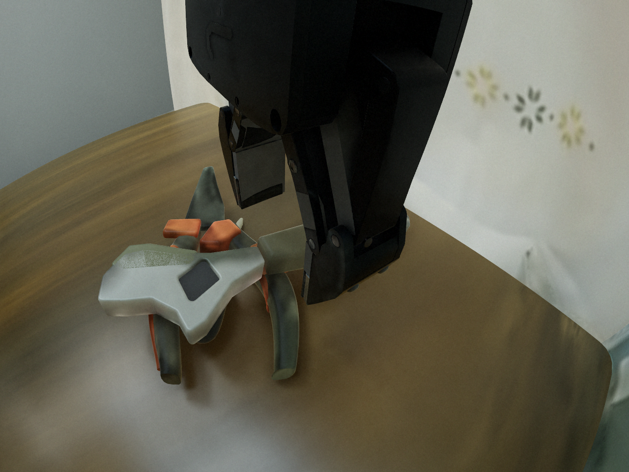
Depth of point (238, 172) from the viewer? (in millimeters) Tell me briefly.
About 144 mm from the camera.

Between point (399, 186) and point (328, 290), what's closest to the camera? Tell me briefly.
Point (399, 186) is closest.

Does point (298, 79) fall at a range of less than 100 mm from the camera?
Yes.

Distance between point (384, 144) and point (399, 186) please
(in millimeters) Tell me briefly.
roughly 20 mm

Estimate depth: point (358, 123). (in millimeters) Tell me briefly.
About 74 mm from the camera.

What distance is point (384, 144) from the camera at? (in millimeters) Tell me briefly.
Maybe 60 mm.

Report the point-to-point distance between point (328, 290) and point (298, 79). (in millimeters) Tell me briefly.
Best guess: 72 mm.

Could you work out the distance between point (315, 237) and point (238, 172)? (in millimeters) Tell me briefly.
About 69 mm, straight-line.

